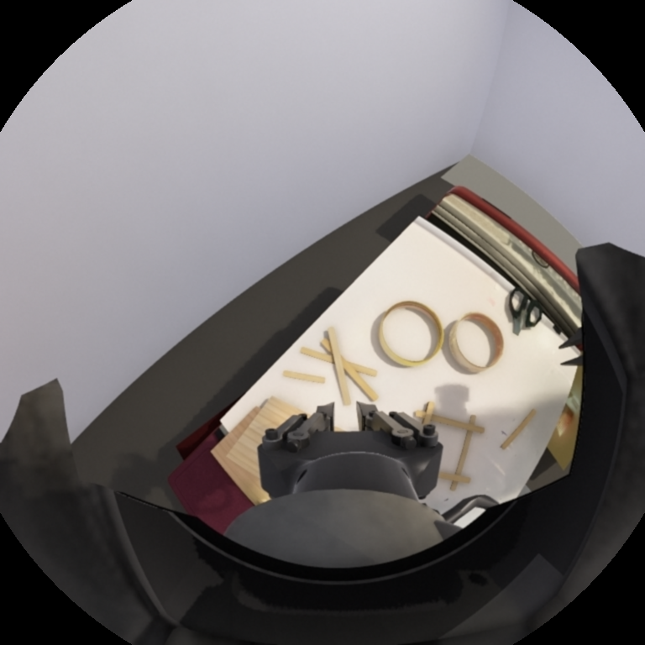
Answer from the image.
**Question:** How should the TCP move, along its own three axes, to reach the beige tape roll @ (497, 333)? (in mm)
**Answer:** right 247, up 59 and forward 128

**Question:** How far ahead of your fingertips is the yellow tape roll @ (437, 324), counting only the way the gripper faces? (in mm) Digits only.
**Answer:** 137

**Question:** How should I move — left/right, up/down — so the gripper aims at the tan popsicle stick @ (338, 361)? (in mm)
**Answer:** left 6 and up 24

**Question:** Work out how far the gripper fingertips are from the black scissors @ (516, 319). (in mm) Digits only.
**Answer:** 353

**Question:** How far must I translate sideways so my jaws align with the spot at (495, 355)? (in mm)
**Answer:** right 243

**Question:** How deep is the spot at (334, 342) relative to the fingertips, in the gripper's pointing direction? (in mm) Digits only.
**Answer:** 130

**Question:** Quick one: depth of the spot at (409, 365)? (in mm) Digits only.
**Answer:** 345

